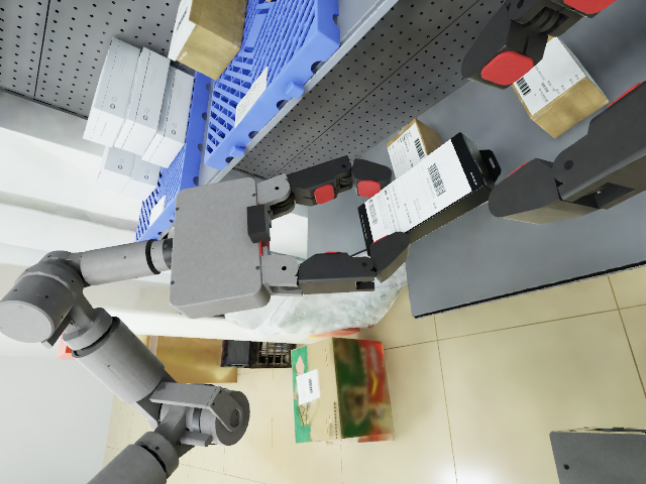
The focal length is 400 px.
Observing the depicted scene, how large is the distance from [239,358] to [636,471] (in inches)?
74.04

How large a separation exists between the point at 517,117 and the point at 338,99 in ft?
1.252

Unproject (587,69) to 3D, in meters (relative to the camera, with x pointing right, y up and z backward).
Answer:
(0.444, 0.290, -0.675)

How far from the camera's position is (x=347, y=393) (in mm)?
1514

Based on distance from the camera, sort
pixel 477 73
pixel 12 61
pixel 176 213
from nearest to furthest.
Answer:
pixel 477 73 → pixel 176 213 → pixel 12 61

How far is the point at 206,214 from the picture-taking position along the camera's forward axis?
531 mm

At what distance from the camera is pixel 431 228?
0.487 m

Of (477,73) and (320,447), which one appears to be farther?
(320,447)

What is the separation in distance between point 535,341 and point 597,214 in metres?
0.436

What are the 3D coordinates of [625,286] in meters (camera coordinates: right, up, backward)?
(0.819, -0.122, -1.093)

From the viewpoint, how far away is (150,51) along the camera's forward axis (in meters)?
0.771

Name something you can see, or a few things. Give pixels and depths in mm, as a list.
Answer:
- cardboard carton (340,371): 1533 mm
- blue slatted platform (252,100): 513 mm
- flat black box (457,176): 450 mm
- small brown box (195,29): 582 mm

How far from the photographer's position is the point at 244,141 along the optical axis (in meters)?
0.578

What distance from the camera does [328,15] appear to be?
436mm

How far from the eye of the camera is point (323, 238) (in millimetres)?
1182

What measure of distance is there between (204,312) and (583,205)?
15.97 inches

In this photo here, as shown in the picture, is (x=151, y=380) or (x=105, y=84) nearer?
(x=151, y=380)

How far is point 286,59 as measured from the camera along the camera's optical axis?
18.19 inches
